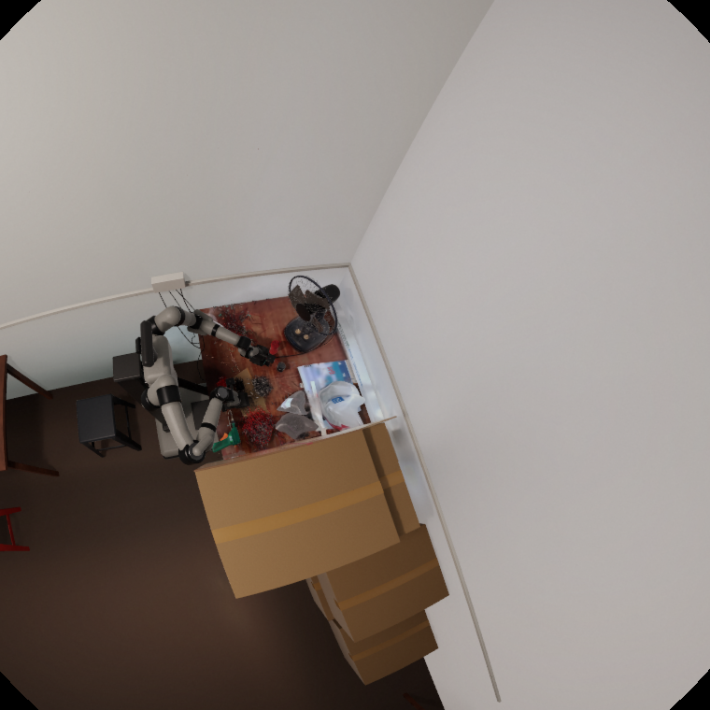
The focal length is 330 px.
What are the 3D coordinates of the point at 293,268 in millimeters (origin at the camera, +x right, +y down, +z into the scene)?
(-340, -481, 1754)

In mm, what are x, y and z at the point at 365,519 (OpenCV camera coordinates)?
(41, 625, 1131)

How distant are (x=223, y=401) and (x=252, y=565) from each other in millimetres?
655

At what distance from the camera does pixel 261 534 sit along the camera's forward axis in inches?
39.21

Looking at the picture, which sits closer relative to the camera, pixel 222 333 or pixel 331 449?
pixel 331 449

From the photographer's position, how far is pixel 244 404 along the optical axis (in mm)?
1422

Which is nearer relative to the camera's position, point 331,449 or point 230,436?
point 331,449

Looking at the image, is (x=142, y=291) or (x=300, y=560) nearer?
(x=300, y=560)

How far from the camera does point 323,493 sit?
1.13m

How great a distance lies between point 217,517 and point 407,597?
1.11m

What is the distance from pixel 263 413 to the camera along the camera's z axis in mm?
1683

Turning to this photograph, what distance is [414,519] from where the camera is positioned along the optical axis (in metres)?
1.25

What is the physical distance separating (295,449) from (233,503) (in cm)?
30.7

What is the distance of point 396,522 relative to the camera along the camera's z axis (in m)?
1.23

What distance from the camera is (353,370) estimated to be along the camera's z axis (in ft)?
6.34

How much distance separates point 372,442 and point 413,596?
37.05 inches

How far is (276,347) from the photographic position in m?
1.76
